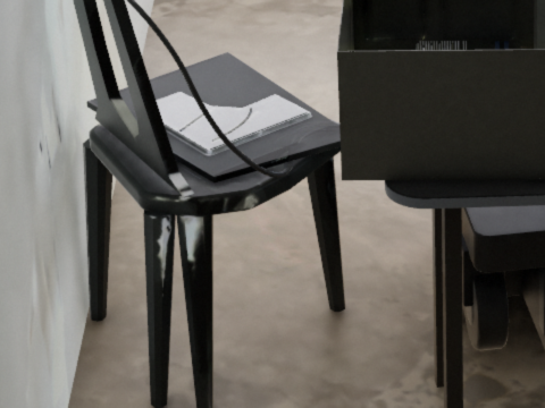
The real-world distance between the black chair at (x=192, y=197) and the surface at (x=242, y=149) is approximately 0.17 m.
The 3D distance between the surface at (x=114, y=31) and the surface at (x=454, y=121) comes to 0.77 m.
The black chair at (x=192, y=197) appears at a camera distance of 4.03 m.
